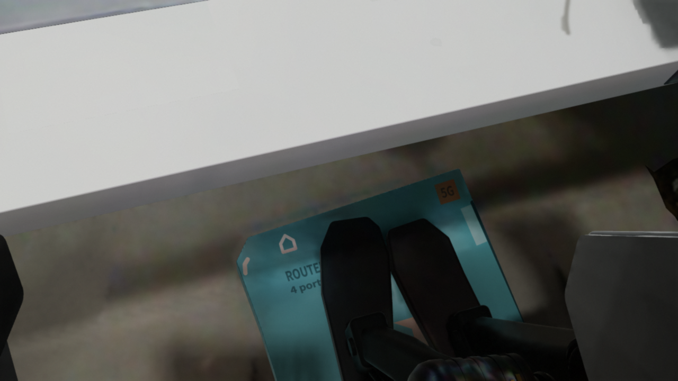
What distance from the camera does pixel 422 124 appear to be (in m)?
0.348

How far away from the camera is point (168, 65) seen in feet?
1.111

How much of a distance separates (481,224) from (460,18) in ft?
2.504

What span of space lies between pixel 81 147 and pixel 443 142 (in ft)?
2.959

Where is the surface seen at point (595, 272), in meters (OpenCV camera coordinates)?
(0.031, 0.010, 0.097)

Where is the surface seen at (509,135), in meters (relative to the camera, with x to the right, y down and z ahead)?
(0.252, -0.081, 1.201)

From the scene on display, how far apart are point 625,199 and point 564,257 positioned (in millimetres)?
135

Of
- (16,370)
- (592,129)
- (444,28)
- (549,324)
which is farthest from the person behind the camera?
(592,129)

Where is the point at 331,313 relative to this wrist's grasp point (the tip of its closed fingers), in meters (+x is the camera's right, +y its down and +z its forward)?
(-0.003, 0.144, 0.903)

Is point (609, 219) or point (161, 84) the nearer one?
point (161, 84)

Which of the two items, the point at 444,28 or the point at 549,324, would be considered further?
the point at 549,324

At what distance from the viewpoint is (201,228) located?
110.2cm

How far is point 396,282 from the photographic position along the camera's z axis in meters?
1.053

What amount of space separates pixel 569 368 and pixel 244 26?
389mm

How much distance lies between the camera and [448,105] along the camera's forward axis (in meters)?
0.345

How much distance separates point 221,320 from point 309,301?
0.120m

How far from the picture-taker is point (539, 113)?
1.237 feet

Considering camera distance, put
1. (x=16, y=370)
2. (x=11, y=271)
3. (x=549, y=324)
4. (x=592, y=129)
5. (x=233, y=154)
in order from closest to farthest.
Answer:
1. (x=11, y=271)
2. (x=233, y=154)
3. (x=16, y=370)
4. (x=549, y=324)
5. (x=592, y=129)

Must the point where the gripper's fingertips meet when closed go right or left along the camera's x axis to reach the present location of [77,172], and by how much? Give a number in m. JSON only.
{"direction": "left", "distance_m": 0.096}

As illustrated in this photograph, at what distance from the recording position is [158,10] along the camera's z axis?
0.347 m

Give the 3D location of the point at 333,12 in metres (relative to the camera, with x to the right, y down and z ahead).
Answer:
(-0.002, -0.078, 0.356)

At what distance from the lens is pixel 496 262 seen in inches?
42.68

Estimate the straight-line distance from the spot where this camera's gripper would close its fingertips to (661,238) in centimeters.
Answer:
4.7

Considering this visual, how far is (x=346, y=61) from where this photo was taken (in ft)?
1.141

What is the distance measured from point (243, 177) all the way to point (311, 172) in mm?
802

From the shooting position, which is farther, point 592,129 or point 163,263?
point 592,129

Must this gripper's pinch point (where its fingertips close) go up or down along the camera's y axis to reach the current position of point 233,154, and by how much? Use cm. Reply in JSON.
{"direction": "up", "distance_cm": 2.4}
